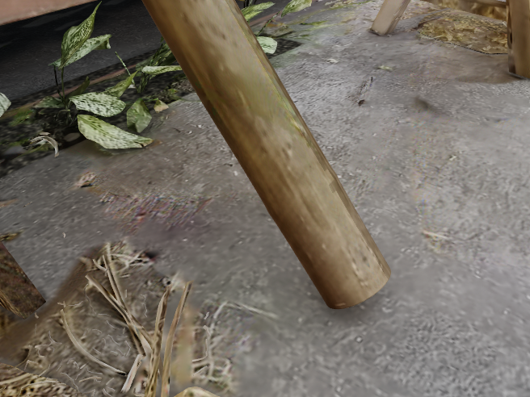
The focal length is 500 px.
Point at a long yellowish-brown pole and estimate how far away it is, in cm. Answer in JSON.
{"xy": [270, 119], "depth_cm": 51.2}
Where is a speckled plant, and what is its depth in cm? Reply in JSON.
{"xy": [291, 8], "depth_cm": 120.9}
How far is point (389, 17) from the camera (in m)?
1.279
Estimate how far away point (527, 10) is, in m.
1.017
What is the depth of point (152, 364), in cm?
52.5
